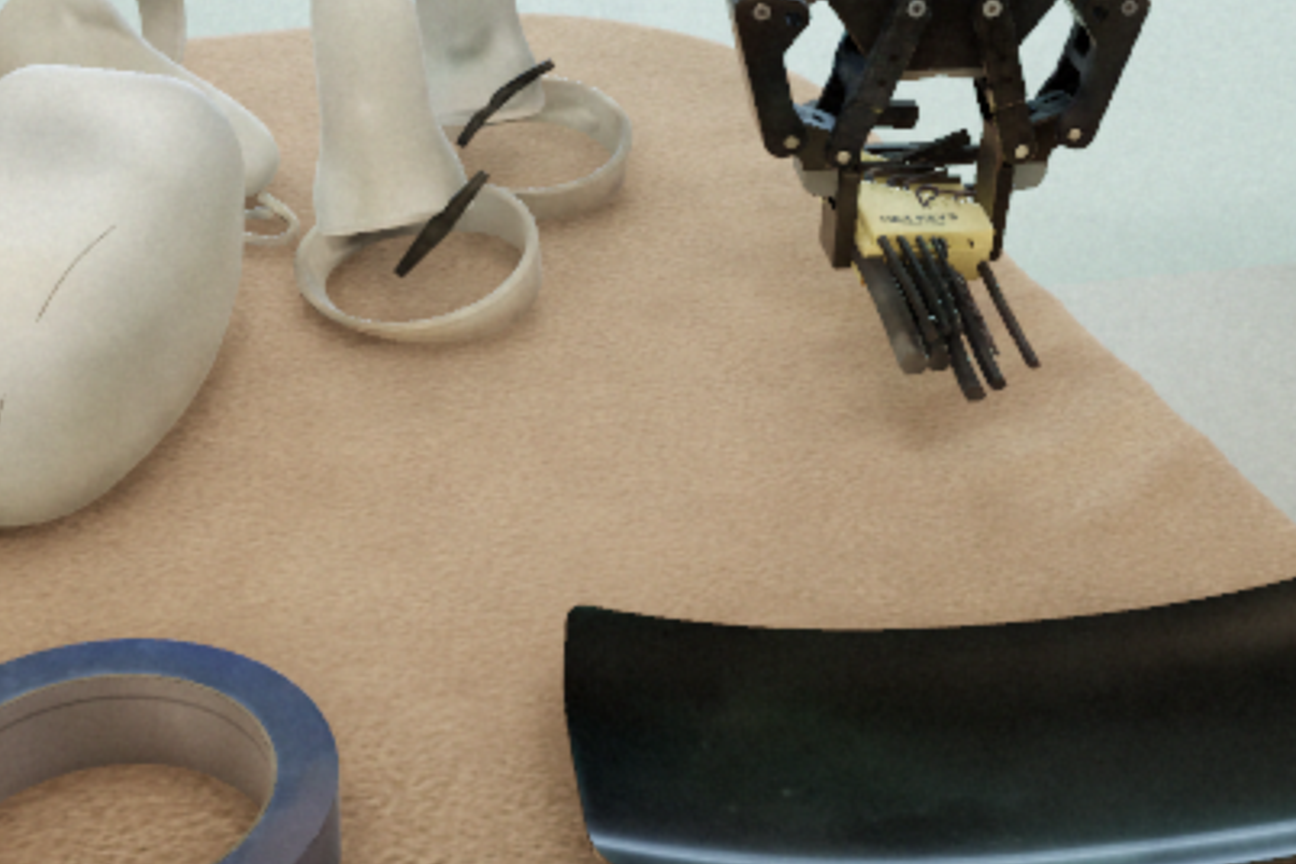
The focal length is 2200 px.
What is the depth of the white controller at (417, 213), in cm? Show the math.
Actual size ≈ 10.9 cm
Endpoints: (417, 20), (417, 341)
Apparent size = 341 - 20 = 321 px
Distance from the camera = focal length · actual size / apparent size = 2200 · 10.9 / 321 = 74.7 cm
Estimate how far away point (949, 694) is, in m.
0.606
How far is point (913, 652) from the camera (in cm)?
61.0
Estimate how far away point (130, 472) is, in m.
0.675
